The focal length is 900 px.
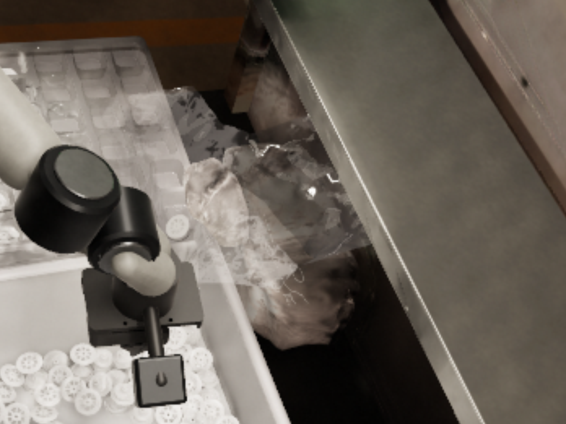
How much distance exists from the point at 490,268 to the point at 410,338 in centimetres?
31.9

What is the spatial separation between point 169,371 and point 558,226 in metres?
0.33

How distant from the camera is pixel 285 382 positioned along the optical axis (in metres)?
1.04

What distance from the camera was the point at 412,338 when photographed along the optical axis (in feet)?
3.20

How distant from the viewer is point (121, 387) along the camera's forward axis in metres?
0.95

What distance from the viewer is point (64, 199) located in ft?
2.07

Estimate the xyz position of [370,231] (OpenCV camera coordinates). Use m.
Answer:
(0.066, 0.015, 0.694)

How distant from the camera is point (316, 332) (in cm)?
101.7

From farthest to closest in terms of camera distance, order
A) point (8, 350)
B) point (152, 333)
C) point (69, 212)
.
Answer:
point (8, 350) > point (152, 333) > point (69, 212)

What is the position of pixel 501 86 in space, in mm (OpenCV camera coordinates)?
(195, -111, 824)

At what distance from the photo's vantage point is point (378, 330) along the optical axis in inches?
41.04

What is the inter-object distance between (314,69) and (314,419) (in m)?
0.44

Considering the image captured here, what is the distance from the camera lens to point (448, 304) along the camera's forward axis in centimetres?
64.4

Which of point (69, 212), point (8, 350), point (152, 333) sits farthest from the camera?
point (8, 350)

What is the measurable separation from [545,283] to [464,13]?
30.0 centimetres

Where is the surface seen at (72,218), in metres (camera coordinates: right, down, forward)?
(-0.150, 0.005, 0.638)

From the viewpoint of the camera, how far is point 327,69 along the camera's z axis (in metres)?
0.77

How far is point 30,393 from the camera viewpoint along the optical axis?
0.94 metres

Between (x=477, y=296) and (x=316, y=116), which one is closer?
(x=477, y=296)

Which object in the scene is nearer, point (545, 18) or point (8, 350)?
point (545, 18)

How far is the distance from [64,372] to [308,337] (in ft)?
0.90

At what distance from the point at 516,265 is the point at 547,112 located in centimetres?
16.0

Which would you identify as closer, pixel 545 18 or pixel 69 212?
pixel 69 212
